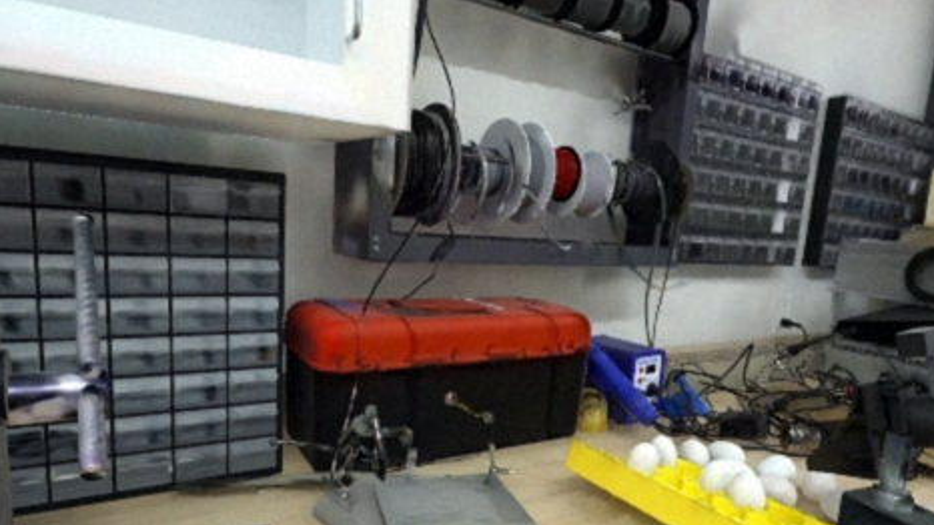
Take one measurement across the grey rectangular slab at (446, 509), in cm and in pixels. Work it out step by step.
Real size ≈ 15.9 cm
Edge pixels: (381, 518), (518, 501)
Apparent size = √((518 - 381)² + (518 - 501)²) = 138 px
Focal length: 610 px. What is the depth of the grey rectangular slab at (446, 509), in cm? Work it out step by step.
Distance from the camera = focal length · real size / apparent size = 610 · 15.9 / 138 = 70.3 cm
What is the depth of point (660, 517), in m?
0.67
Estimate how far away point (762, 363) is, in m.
1.49
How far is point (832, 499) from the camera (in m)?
0.79
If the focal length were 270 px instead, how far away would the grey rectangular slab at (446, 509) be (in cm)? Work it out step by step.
Distance from the camera = focal length · real size / apparent size = 270 · 15.9 / 138 = 31.1 cm
